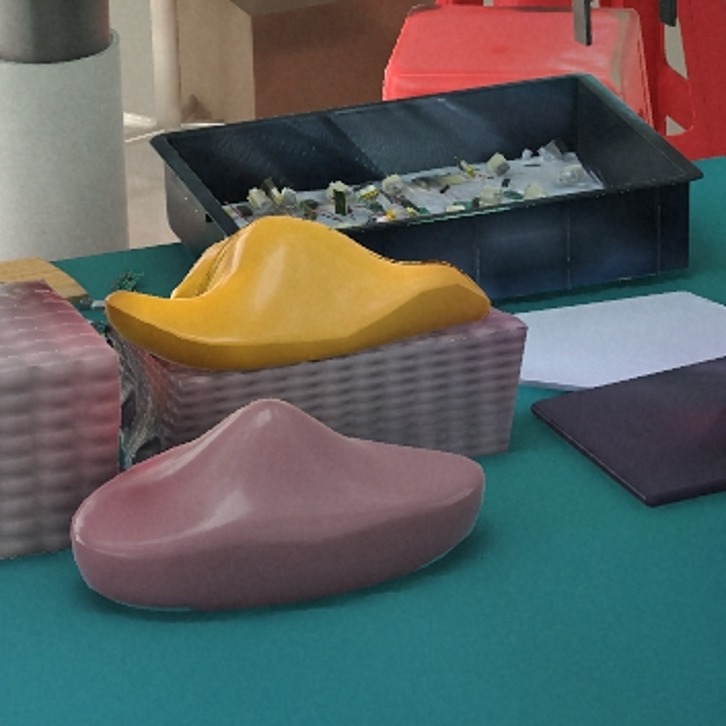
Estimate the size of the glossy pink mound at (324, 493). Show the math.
Actual span ≈ 37.6 cm
Edge pixels: (70, 532), (482, 469)
Span in pixels = √((482 - 70)² + (532 - 469)²) = 417 px
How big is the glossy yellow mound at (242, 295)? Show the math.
Actual span ≈ 31.6 cm
Edge pixels: (109, 318), (446, 262)
Span in pixels = √((446 - 109)² + (318 - 262)²) = 342 px
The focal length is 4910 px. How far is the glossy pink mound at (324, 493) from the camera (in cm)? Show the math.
Depth = focal length × actual span / span in pixels = 4910 × 37.6 / 417 = 442.7 cm
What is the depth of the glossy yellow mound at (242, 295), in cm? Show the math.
Depth = focal length × actual span / span in pixels = 4910 × 31.6 / 342 = 453.7 cm
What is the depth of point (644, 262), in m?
4.88
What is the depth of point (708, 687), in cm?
407.4
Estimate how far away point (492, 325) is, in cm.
449.9
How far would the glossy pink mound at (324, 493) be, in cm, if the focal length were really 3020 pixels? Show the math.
Depth = focal length × actual span / span in pixels = 3020 × 37.6 / 417 = 272.3 cm
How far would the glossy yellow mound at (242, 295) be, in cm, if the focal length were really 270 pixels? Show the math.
Depth = focal length × actual span / span in pixels = 270 × 31.6 / 342 = 24.9 cm
